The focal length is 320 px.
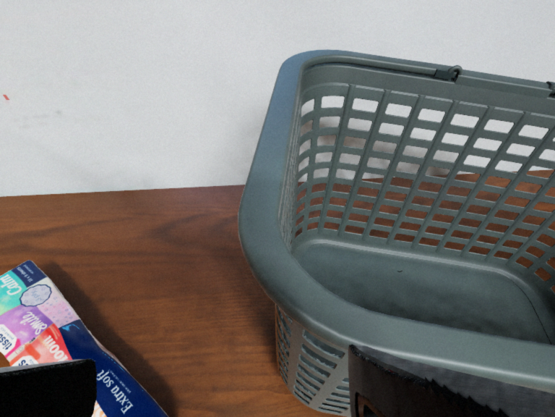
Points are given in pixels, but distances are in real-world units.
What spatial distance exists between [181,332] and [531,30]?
0.66 m

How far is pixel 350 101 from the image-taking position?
1.122 ft

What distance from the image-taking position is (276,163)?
184mm

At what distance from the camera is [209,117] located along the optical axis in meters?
0.48

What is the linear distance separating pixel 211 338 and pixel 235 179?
284 millimetres

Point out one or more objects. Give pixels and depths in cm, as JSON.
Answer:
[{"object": "grey plastic basket", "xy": [507, 344], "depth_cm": 11.9}]

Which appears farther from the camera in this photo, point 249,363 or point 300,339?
point 249,363

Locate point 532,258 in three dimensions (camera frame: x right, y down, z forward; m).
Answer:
(0.354, 0.070, 0.442)

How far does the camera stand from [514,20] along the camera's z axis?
0.47 meters

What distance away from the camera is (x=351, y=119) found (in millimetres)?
532

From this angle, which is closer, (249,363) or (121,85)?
(249,363)

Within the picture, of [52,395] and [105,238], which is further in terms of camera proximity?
[105,238]

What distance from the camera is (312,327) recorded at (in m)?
0.12

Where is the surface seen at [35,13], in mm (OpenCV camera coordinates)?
(-269, -216, 353)

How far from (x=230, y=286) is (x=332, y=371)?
256 mm

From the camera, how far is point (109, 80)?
417mm

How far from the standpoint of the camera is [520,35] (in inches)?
19.00

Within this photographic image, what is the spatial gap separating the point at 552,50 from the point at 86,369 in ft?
2.35
